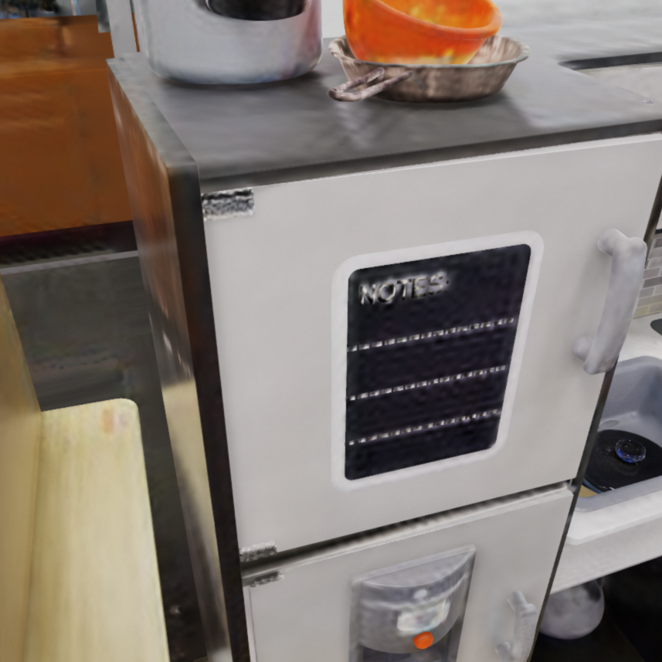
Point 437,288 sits 42 cm from the camera.
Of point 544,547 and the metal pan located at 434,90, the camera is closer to the metal pan located at 434,90.
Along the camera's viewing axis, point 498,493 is 54 cm out.
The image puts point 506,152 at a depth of 39 cm.
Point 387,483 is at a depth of 50 cm.
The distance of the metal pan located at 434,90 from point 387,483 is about 26 cm.
